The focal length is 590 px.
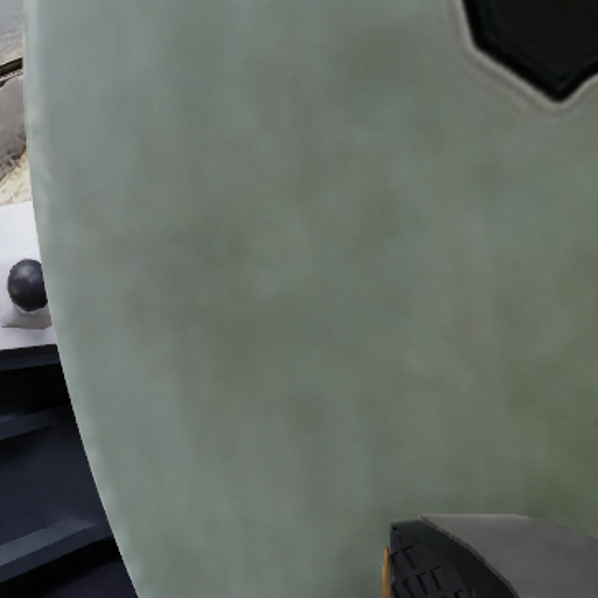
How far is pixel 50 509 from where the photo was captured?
0.612m

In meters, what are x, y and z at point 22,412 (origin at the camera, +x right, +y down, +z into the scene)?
(-0.308, 0.132, 0.604)

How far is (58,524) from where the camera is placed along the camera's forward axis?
611mm

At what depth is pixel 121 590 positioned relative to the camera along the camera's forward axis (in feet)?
1.957

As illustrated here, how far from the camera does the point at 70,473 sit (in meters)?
0.629

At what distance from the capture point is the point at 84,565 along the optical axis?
66.2cm

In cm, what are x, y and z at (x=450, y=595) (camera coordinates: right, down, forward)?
(1.0, 2.1, 3.7)

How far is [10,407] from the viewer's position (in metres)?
0.637

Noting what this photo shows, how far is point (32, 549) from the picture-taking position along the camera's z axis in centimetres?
57.0

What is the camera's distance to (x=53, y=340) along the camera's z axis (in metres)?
0.528

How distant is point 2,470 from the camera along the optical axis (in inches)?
22.92

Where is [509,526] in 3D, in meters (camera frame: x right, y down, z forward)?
(0.015, 0.018, 0.041)
